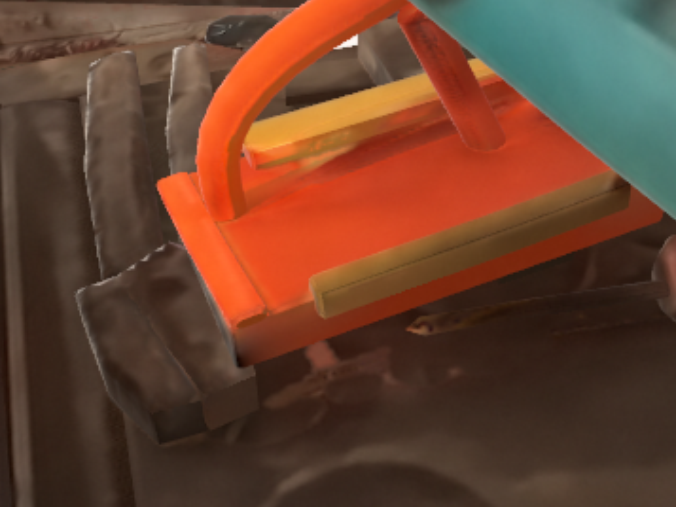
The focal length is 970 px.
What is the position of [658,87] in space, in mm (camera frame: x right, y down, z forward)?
(41, -21, 124)

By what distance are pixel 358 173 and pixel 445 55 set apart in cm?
4.8

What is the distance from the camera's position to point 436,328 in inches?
11.37

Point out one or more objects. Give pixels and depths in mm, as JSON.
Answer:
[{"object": "orange sanding block", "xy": [296, 199], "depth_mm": 301}]

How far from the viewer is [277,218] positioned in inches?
11.61

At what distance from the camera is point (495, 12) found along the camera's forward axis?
0.14 meters

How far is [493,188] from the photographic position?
0.30 metres

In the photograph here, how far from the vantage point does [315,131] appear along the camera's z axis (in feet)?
1.03

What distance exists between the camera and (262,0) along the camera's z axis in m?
1.66

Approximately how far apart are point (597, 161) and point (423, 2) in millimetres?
160

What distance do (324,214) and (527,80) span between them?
6.20 inches

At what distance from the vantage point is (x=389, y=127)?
12.64 inches

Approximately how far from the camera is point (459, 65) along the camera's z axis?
288 millimetres

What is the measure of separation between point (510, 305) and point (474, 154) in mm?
52

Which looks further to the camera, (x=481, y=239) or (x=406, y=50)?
(x=406, y=50)

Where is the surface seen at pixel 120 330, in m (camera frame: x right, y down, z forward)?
(-0.065, 0.023, 0.289)

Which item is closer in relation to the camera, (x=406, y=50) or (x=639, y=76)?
(x=639, y=76)
